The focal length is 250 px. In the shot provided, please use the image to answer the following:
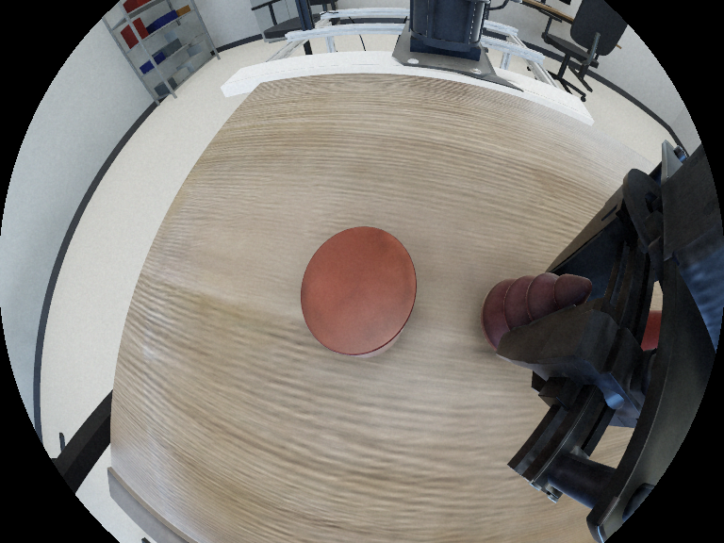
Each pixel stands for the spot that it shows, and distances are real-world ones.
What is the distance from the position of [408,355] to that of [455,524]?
9.4cm

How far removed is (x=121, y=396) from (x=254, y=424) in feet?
0.400

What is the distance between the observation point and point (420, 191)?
13.4 cm

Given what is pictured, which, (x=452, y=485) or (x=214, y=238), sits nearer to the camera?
(x=452, y=485)

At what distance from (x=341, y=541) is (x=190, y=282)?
16.7 centimetres

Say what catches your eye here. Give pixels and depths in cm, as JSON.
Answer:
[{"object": "red cylinder", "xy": [348, 287], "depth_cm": 7.5}]

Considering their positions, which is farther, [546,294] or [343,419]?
[343,419]

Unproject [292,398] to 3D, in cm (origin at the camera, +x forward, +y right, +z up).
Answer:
(10.1, -3.2, -5.8)

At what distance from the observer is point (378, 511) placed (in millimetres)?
77

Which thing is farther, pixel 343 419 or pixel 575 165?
pixel 575 165

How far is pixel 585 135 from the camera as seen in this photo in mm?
148

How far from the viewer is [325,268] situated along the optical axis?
78 millimetres

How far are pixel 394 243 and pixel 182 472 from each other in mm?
173

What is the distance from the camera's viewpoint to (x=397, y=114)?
6.37 inches

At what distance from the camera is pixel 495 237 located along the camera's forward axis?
120 mm

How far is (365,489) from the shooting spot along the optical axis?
0.083 metres

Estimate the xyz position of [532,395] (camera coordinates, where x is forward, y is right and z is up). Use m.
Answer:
(0.090, 0.081, -0.059)

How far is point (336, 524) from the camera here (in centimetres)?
7.5
